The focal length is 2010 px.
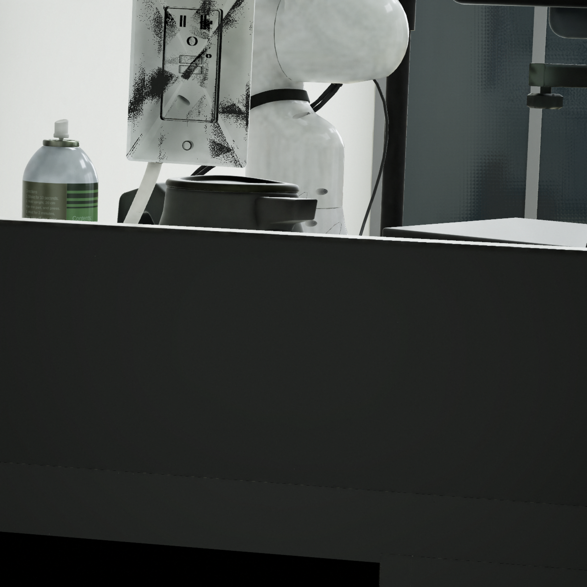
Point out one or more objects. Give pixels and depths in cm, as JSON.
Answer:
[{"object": "white strip", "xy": [148, 177], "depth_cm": 123.6}, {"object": "spray can", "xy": [50, 174], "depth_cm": 171.8}]

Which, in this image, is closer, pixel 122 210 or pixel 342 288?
pixel 342 288

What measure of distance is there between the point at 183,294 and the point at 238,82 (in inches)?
5.18

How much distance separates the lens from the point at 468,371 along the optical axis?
119.0 cm

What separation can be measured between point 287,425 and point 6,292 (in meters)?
0.192

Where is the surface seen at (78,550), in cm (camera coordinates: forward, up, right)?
(128.9, -16.4, -13.8)

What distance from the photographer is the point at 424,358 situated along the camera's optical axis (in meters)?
1.194

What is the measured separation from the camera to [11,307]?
1.239 meters

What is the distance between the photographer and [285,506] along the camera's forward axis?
122.0cm

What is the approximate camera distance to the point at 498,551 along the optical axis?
1.198 metres

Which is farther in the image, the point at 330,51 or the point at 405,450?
the point at 330,51

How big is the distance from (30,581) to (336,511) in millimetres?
219

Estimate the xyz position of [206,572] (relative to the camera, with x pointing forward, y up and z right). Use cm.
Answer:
(127.5, -17.7, -5.5)

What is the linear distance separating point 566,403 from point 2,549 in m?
0.381

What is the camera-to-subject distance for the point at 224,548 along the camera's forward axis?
1230 millimetres

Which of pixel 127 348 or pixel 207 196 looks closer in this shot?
pixel 127 348

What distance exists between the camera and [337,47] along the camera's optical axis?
7.081 feet

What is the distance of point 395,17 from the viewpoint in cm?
216.3
